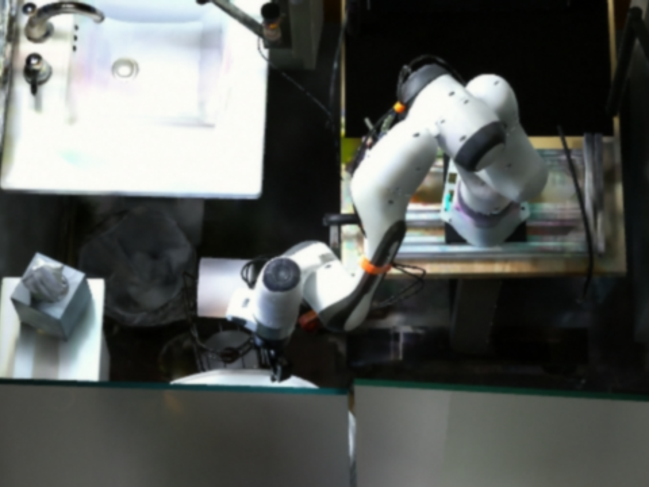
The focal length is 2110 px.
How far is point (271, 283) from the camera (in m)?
3.830
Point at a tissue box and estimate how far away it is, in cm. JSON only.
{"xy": [61, 325], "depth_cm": 424.5}
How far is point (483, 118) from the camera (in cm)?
375.2
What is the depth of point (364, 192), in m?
3.777
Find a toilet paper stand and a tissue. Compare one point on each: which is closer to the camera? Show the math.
Toilet paper stand: pixel (196, 342), depth: about 480.3 cm
Tissue: pixel (42, 287), depth: about 419.6 cm
Compare the depths: 419.6 < 480.3
Answer: tissue
